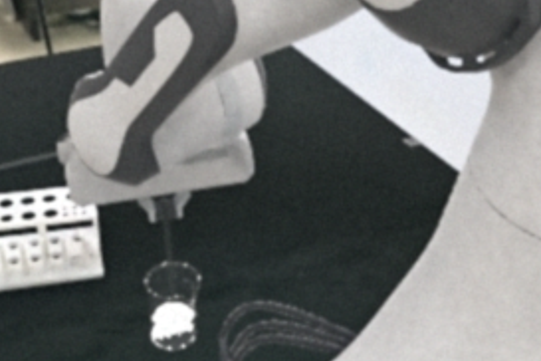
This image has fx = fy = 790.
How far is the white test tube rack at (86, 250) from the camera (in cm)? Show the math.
Real size ≈ 13.3 cm
Opposite edges: (3, 194), (13, 289)
Apparent size = √((13 - 3)² + (289 - 194)²) = 96 px
Distance = focal length × real size / apparent size = 790 × 13.3 / 96 = 109.4 cm
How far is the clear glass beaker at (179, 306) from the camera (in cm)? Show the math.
Real size ≈ 6.0 cm
Opposite edges: (149, 306), (197, 306)
Apparent size = 197 - 149 = 48 px
Distance = focal length × real size / apparent size = 790 × 6.0 / 48 = 98.8 cm
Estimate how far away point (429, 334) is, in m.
0.471
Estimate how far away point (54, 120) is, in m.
1.420
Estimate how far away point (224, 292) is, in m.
1.124
